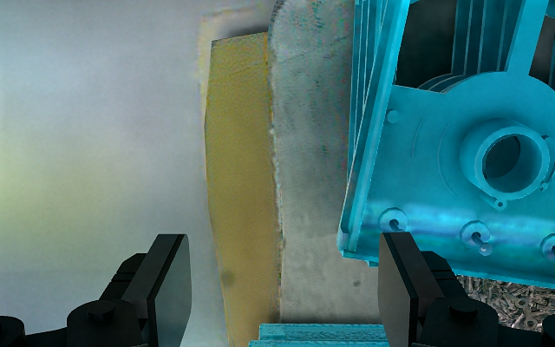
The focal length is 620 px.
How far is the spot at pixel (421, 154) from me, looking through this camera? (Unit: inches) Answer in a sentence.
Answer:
Seen from the camera, the spot at pixel (421, 154) lies at a depth of 8.6 in.
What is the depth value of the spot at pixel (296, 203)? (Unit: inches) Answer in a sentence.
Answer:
Measured from the camera, the spot at pixel (296, 203) is 11.6 in away.
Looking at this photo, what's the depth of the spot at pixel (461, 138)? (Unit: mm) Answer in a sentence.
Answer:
The spot at pixel (461, 138) sits 217 mm from the camera.
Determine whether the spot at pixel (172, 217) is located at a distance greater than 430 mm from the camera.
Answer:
no
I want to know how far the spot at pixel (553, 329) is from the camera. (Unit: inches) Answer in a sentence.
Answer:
The z-distance from the camera to the spot at pixel (553, 329) is 4.1 in.
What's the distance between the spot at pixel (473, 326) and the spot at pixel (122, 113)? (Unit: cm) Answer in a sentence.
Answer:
distance from the spot at pixel (473, 326) to the spot at pixel (122, 113) is roughly 23.7 cm
